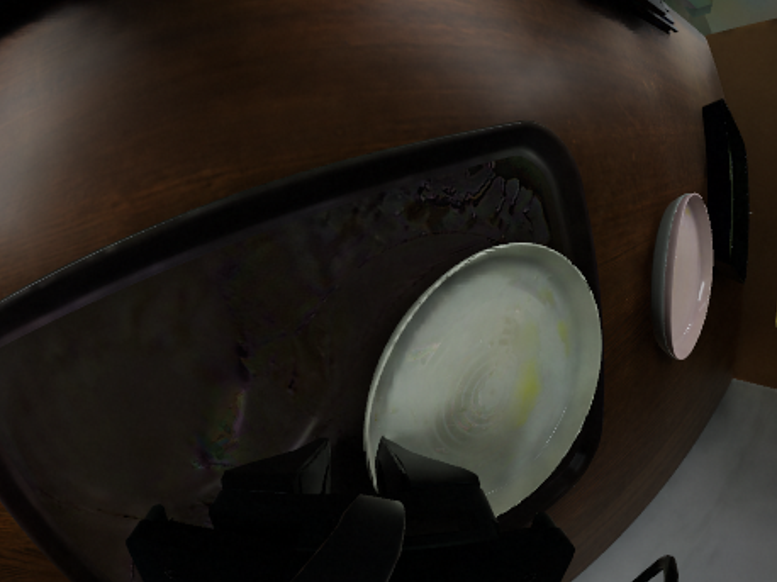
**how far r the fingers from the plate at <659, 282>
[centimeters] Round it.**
roughly 31 centimetres

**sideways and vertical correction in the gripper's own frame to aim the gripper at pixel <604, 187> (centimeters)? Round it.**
Move 20 centimetres right and 15 centimetres up.

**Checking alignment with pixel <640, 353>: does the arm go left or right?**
Right!

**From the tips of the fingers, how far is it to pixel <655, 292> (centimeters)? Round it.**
The gap is 31 centimetres.

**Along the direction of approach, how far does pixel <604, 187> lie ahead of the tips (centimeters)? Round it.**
That'd be 10 centimetres.

